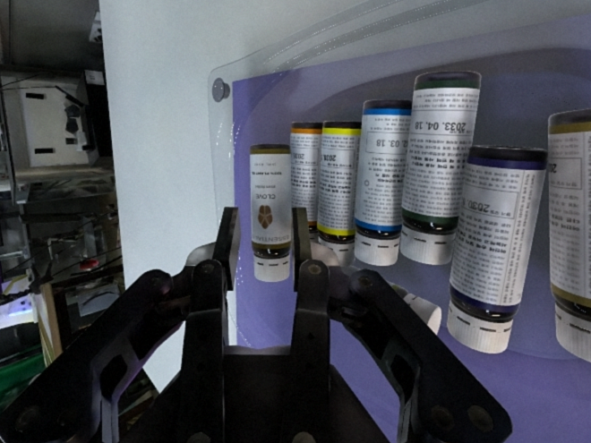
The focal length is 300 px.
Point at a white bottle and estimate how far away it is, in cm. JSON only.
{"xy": [268, 157], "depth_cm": 16.5}
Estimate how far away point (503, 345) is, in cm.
11.6
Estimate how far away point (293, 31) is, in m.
0.20
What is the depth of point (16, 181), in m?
1.54
